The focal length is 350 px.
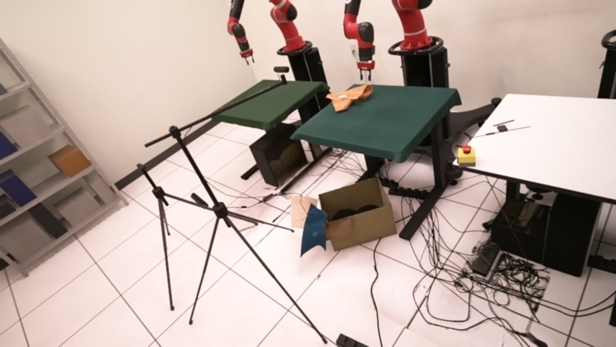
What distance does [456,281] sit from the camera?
6.065 ft

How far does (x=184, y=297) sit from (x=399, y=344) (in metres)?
1.436

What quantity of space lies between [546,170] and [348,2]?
130.8 centimetres

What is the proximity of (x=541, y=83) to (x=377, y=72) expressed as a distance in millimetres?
1444

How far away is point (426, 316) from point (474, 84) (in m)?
2.074

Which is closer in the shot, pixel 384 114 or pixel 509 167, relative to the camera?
pixel 509 167

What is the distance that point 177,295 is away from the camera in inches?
93.51

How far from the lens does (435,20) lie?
284.2cm

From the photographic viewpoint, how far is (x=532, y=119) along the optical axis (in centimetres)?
161.4

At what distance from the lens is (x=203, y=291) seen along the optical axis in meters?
2.332

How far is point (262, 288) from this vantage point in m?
2.209

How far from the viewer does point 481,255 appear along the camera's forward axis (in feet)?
6.235

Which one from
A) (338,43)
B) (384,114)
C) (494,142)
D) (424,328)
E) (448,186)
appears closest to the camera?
(494,142)

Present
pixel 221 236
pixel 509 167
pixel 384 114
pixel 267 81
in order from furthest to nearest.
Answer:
1. pixel 267 81
2. pixel 221 236
3. pixel 384 114
4. pixel 509 167

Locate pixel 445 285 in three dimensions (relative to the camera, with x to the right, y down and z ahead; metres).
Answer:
(0.742, 0.606, 1.863)

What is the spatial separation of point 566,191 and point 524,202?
72.1 centimetres

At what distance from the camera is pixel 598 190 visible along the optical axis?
3.933 ft

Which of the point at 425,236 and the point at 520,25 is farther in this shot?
the point at 520,25

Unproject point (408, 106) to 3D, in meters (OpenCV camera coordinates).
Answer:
(0.595, -0.399, 2.051)

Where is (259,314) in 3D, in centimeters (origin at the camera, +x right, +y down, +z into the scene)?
(-28.9, 84.0, 206.3)

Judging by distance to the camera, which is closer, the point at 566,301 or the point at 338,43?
the point at 566,301

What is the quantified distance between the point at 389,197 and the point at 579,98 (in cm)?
125.6

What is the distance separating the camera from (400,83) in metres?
3.426
